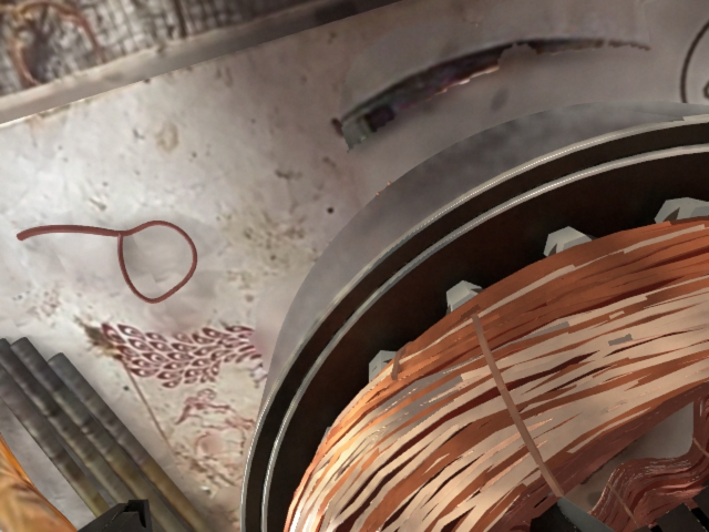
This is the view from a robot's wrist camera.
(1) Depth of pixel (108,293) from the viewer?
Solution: about 125 millimetres
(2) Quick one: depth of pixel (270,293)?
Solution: about 126 millimetres
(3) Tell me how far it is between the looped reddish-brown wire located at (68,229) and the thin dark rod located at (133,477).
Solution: about 72 millimetres
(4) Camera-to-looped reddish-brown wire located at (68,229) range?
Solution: about 116 millimetres
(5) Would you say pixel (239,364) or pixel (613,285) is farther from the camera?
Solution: pixel (239,364)
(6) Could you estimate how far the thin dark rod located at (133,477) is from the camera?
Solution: about 141 millimetres
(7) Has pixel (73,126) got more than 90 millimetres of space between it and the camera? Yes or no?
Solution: yes
